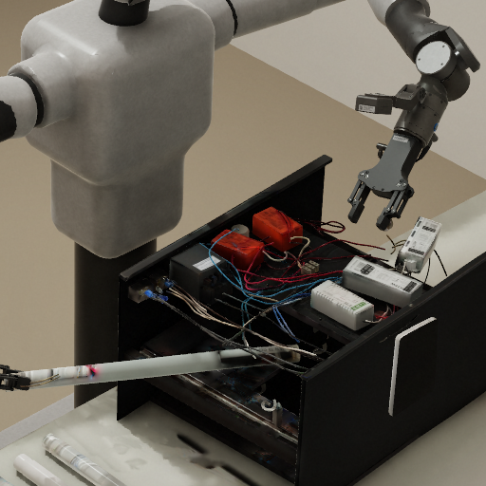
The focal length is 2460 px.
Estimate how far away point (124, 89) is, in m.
3.569
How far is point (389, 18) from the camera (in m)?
3.838
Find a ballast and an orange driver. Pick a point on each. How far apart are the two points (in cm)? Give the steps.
Ballast: pixel (362, 280), depth: about 345.0 cm
Orange driver: pixel (261, 224), depth: about 357.6 cm
Gap in the image plane: about 16.4 cm
Depth gap = 357.6 - 345.0 = 12.6 cm
Distance = sqrt(gap in the image plane^2 + depth gap^2) = sqrt(16.4^2 + 12.6^2) = 20.7 cm
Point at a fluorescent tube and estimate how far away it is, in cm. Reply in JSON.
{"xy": [75, 460], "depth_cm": 346.0}
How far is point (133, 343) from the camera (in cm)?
352.0
